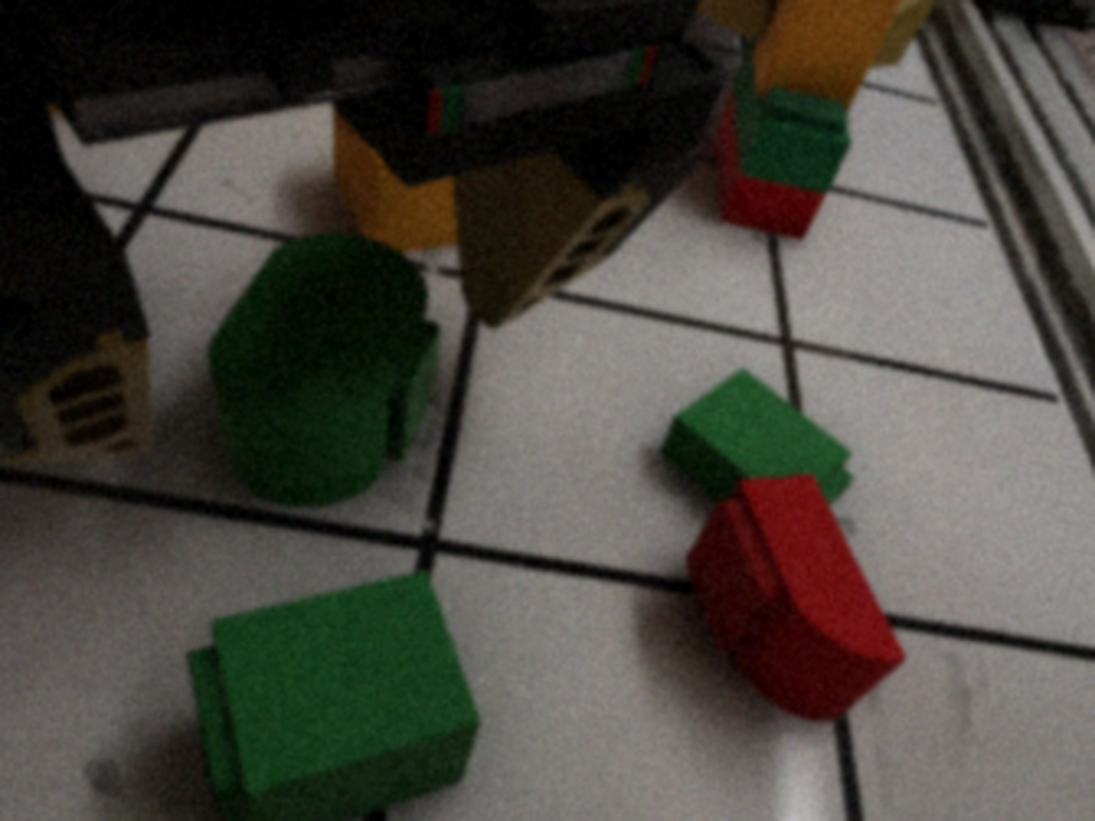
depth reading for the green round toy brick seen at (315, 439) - 0.181 m.
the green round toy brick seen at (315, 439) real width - 0.050 m.
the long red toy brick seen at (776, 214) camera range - 0.304 m.
